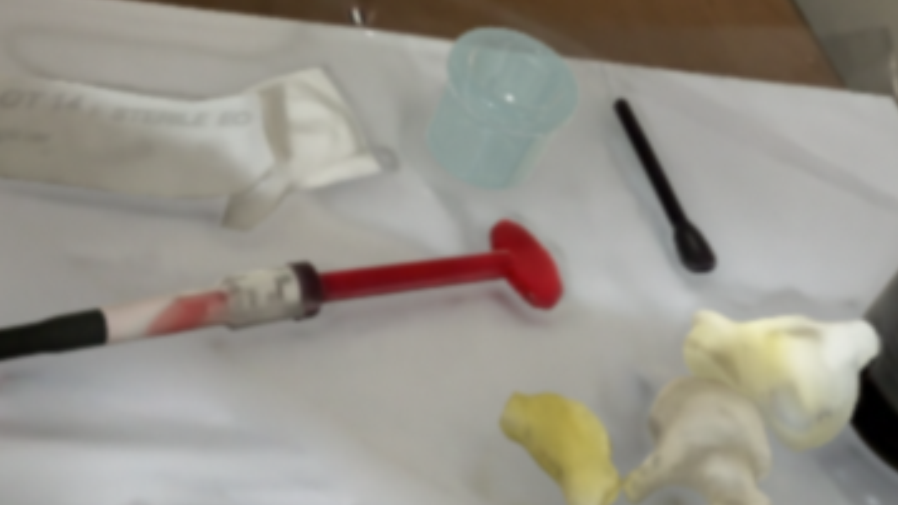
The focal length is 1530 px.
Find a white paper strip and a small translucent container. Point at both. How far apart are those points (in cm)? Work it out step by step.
White paper strip: at (195, 165), depth ≈ 36.5 cm
Small translucent container: at (483, 92), depth ≈ 38.7 cm
Gap in the image plane ≈ 7.0 cm
Depth gap = 38.7 - 36.5 = 2.2 cm
Straight-line distance = √(gap in the image plane² + depth gap²) = √(7.0² + 2.2²) = 7.3 cm
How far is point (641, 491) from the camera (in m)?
0.340
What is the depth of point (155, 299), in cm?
32.5
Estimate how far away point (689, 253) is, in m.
0.412
